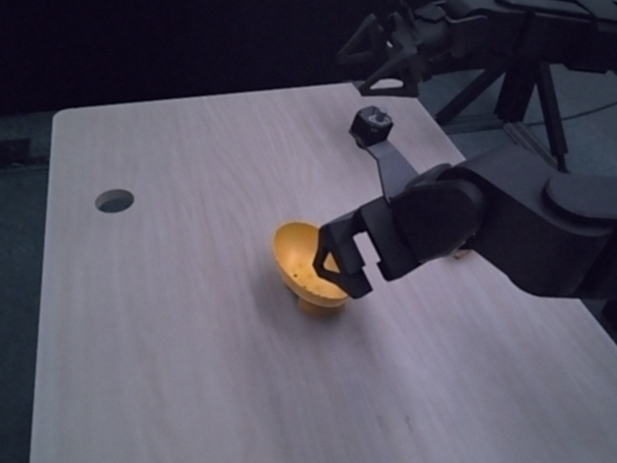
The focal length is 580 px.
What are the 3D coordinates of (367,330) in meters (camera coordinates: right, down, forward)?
(0.064, 0.108, 0.633)

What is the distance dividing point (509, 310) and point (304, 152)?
381 mm

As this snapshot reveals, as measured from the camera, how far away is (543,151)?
1.998 metres

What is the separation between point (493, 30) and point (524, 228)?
1.710 ft

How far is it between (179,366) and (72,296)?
0.158 m

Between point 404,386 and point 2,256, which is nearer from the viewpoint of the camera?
point 404,386

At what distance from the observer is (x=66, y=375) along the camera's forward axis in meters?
0.575

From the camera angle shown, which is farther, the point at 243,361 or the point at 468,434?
the point at 243,361

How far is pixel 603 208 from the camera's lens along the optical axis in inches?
14.07

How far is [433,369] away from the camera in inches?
23.62

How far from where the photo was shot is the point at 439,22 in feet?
2.584

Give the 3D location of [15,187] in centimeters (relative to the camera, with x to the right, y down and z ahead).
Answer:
(-87.3, -13.1, 174.9)

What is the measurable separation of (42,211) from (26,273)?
0.804 ft

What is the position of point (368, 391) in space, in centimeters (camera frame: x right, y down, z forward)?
(5.9, 15.9, 57.7)

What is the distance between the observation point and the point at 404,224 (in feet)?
1.476

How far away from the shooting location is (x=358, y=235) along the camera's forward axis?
74.5 centimetres

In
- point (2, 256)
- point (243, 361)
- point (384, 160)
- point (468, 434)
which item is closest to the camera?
point (384, 160)

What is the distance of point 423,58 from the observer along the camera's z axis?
776 millimetres

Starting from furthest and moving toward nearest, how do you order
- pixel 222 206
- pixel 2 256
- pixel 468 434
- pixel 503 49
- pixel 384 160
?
pixel 2 256 → pixel 503 49 → pixel 222 206 → pixel 468 434 → pixel 384 160

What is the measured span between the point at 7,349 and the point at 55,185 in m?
0.715

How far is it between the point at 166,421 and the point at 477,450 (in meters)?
0.289

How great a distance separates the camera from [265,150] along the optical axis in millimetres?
875

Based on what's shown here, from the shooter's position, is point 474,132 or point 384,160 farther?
point 474,132
